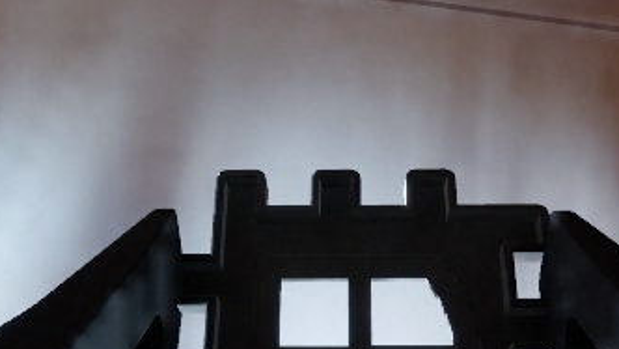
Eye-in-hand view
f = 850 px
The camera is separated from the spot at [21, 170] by 18 cm.
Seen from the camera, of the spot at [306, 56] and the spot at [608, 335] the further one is the spot at [306, 56].
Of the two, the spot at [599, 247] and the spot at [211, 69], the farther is the spot at [211, 69].
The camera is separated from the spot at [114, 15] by 15 cm.
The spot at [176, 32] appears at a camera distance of 15 cm.
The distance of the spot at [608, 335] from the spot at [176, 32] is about 9 cm.
